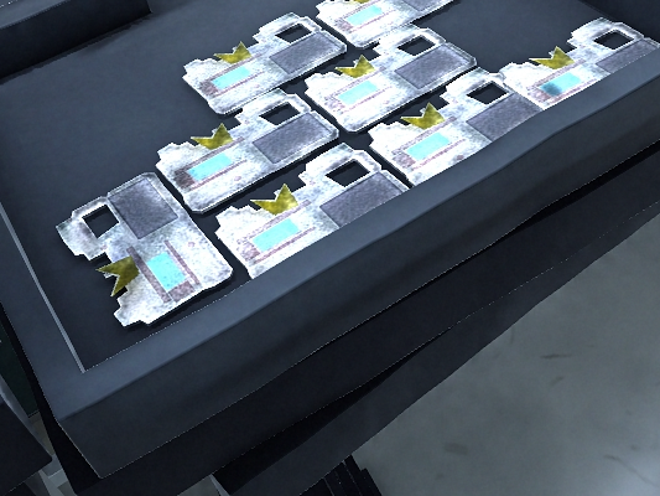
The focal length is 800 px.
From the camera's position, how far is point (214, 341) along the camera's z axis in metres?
0.240

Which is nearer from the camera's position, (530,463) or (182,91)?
(182,91)

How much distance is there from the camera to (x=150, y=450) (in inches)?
10.14

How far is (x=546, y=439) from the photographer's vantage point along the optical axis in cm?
112.6

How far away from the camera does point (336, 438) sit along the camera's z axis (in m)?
0.314

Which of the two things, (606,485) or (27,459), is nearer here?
(27,459)

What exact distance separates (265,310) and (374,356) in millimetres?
70

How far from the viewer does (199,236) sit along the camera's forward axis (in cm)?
29.4

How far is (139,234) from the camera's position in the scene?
297 mm

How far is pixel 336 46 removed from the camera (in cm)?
36.0

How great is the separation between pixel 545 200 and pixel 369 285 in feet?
0.271

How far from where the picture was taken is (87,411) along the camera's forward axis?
0.749 ft

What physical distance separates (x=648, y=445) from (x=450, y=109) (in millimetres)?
931

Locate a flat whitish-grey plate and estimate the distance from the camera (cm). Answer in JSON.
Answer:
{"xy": [250, 148], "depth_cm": 32.2}

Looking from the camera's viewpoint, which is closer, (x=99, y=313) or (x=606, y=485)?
(x=99, y=313)

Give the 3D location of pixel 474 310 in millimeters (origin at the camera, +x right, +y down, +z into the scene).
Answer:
(59, 25, 324)

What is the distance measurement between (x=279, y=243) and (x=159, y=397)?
0.240 feet

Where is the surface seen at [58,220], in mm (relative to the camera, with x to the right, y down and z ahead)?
(-106, -11, 311)
